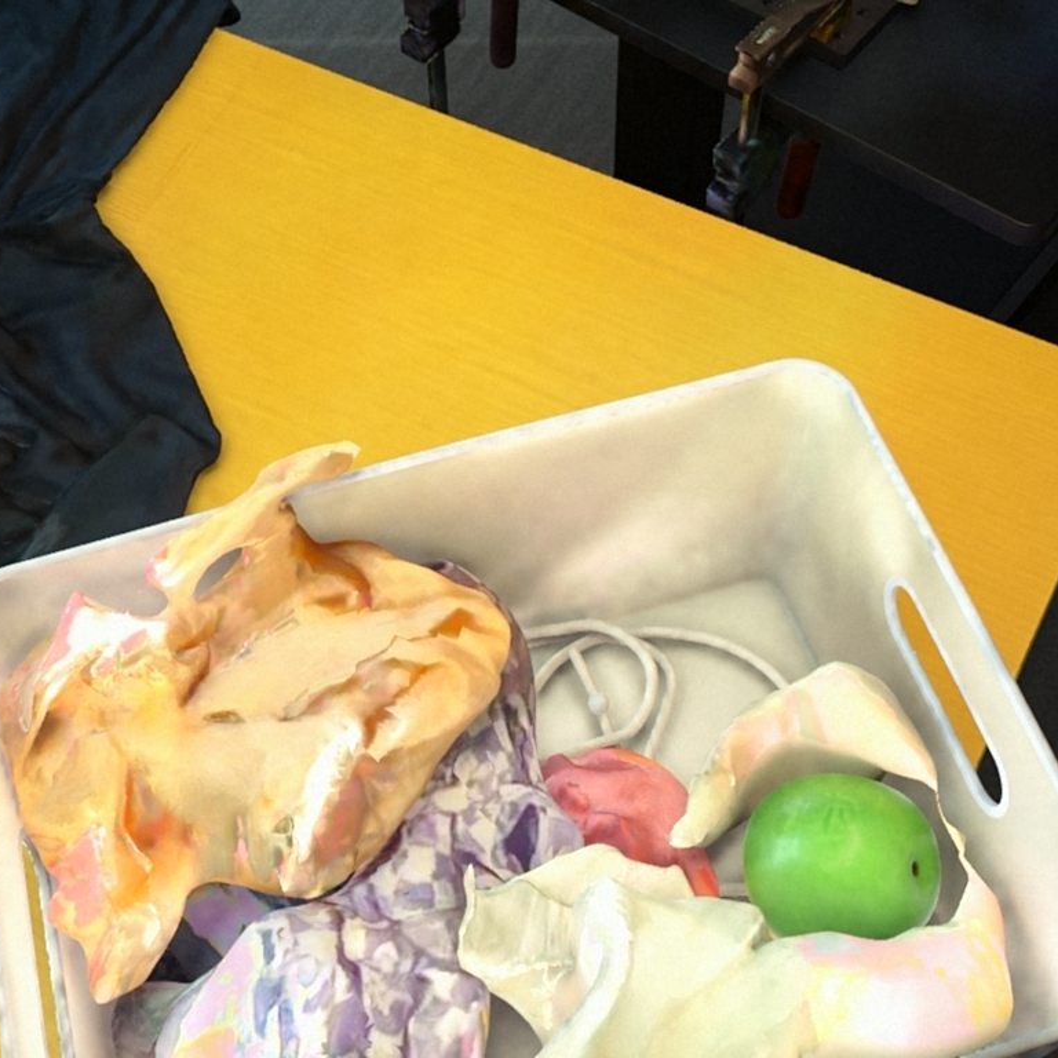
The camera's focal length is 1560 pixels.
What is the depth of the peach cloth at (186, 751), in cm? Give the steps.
True size ≈ 19.7 cm
Opposite edges: (38, 849), (447, 579)
Size in pixels = √((447 − 38)² + (849 − 579)²) = 490 px
Depth = focal length × true size ÷ size in pixels = 1560 × 19.7 ÷ 490 = 62.7 cm
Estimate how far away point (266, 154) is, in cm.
96.7
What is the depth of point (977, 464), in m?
0.827
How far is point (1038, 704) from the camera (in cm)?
154.9
